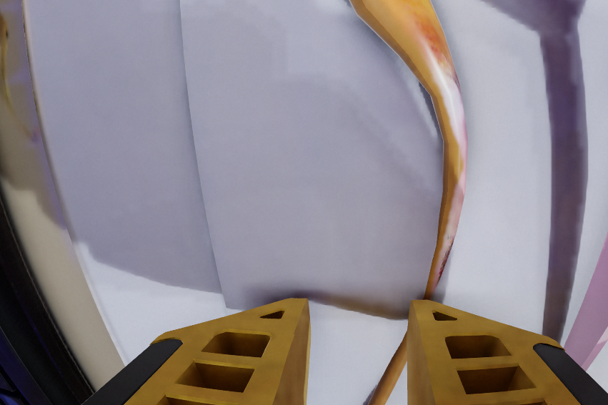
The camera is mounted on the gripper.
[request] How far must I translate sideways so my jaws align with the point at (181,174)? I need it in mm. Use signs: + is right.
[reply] -41
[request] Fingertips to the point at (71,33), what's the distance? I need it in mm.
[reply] 95
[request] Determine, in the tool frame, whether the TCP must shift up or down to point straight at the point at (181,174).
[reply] up
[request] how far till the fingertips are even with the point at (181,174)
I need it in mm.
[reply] 7
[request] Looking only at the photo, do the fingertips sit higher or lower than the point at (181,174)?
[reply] lower
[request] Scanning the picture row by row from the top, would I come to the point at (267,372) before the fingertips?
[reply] no
